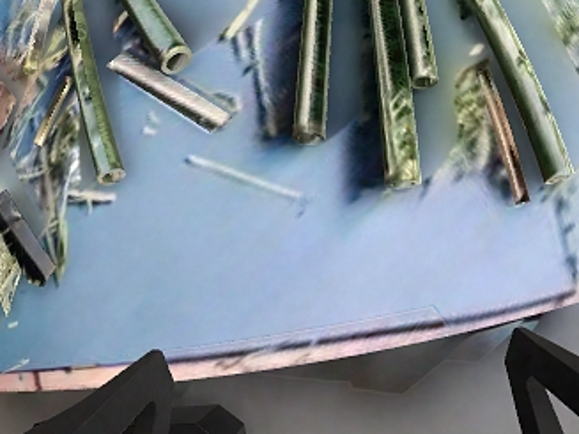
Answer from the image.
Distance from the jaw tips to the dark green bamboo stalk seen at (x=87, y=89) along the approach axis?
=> Around 10.5 inches to go.
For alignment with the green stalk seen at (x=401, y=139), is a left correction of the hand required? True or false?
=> false
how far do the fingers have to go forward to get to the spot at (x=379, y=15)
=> 11.7 inches more.
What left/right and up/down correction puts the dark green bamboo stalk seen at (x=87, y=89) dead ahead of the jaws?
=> Translate 8.2 inches left and 1.9 inches up.
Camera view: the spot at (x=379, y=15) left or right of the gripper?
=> Should be right.
